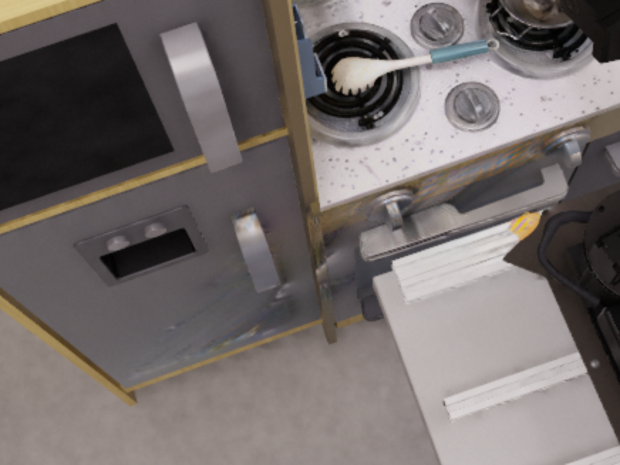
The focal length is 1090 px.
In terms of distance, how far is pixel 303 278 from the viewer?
130.9 cm

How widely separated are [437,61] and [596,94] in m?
0.161

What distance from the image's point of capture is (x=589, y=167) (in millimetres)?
1250

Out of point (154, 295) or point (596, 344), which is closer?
point (596, 344)

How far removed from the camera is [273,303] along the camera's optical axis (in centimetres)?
136.8

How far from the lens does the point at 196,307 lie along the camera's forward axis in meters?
1.271

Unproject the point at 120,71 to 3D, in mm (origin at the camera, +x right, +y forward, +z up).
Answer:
(-125, 718, 106)

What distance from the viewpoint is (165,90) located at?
0.763 m

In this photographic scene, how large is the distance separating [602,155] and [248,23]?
2.069 feet

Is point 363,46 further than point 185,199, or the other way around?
point 363,46

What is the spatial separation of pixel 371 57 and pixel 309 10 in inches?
3.62

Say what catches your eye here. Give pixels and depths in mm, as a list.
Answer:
- white pasta spoon (360,74): 1054 mm
- panel knob (566,145): 1099 mm
- gray door (108,273): 1056 mm

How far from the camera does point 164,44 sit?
27.19 inches

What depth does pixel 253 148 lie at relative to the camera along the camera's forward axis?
2.984 feet

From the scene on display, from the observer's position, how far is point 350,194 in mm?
1057

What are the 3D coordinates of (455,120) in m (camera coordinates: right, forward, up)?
(0.143, 1.070, 0.110)

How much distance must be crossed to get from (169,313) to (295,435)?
415 millimetres

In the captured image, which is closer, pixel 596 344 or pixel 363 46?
pixel 596 344
